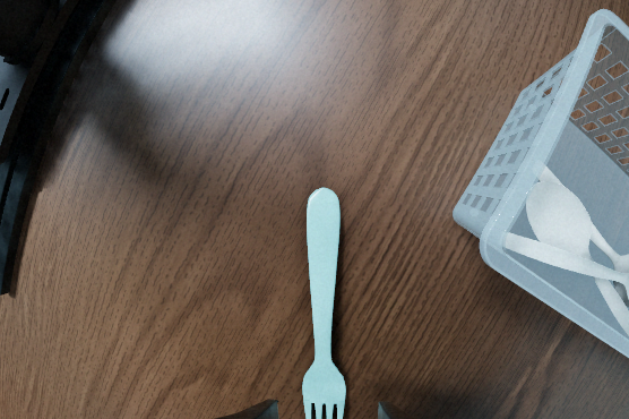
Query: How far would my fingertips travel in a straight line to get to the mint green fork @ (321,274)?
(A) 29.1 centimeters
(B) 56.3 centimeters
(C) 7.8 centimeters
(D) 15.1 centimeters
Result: (C) 7.8 centimeters
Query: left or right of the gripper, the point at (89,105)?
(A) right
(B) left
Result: (B) left
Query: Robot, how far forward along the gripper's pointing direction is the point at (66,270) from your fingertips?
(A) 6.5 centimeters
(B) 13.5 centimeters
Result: (A) 6.5 centimeters
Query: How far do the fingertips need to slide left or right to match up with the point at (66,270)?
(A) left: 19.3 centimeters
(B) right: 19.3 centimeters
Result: (A) left: 19.3 centimeters
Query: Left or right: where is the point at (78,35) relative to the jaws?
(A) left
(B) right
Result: (A) left
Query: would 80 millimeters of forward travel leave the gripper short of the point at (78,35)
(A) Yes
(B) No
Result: (B) No
